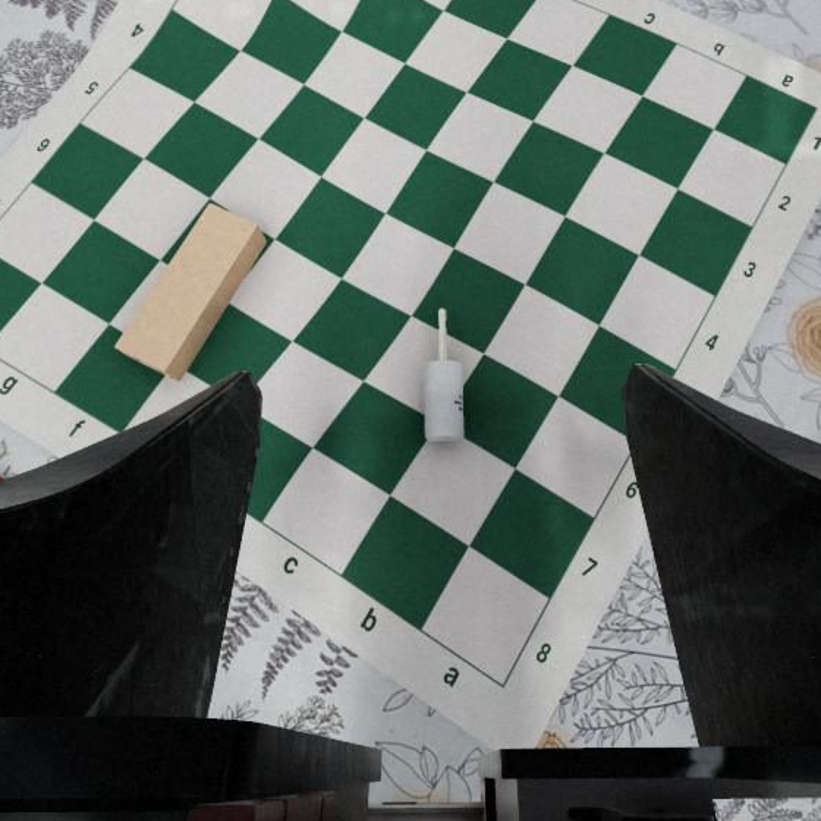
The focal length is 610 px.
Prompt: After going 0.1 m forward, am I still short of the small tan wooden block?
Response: no

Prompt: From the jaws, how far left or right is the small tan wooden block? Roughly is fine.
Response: left: 0.10 m

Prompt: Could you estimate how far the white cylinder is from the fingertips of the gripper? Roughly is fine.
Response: 0.10 m

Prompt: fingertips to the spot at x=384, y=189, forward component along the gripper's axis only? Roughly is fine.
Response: 0.15 m

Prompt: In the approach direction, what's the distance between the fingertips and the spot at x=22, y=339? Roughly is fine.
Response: 0.08 m

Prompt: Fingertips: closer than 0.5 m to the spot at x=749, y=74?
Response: yes

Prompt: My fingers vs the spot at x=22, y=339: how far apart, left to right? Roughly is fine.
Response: left: 0.18 m

